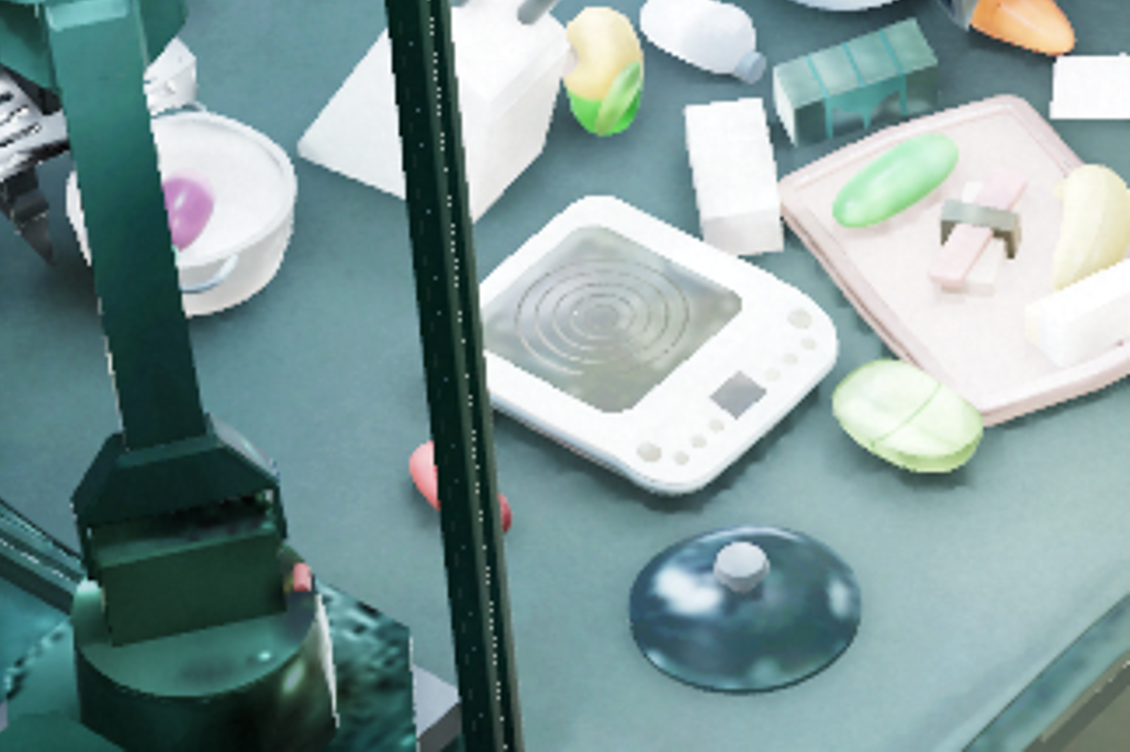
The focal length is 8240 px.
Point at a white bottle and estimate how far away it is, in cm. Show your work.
Pixel: (729, 29)
Edges: (644, 10), (748, 48)
Apparent size = √((748 - 644)² + (48 - 10)²) = 111 px
Real size ≈ 6.3 cm
Depth = focal length · real size / apparent size = 8240 · 6.3 / 111 = 467.7 cm
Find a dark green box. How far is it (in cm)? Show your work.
Pixel: (816, 99)
Edges: (776, 111), (933, 59)
Apparent size = √((933 - 776)² + (111 - 59)²) = 165 px
Real size ≈ 9.0 cm
Depth = focal length · real size / apparent size = 8240 · 9.0 / 165 = 449.5 cm
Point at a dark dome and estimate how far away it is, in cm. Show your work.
Pixel: (687, 624)
Edges: (630, 610), (860, 610)
Apparent size = 860 - 630 = 230 px
Real size ≈ 11.7 cm
Depth = focal length · real size / apparent size = 8240 · 11.7 / 230 = 419.2 cm
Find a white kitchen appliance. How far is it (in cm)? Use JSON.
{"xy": [711, 376], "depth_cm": 430.2}
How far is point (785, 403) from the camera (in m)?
4.295
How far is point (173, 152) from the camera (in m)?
4.490
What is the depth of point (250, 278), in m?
4.413
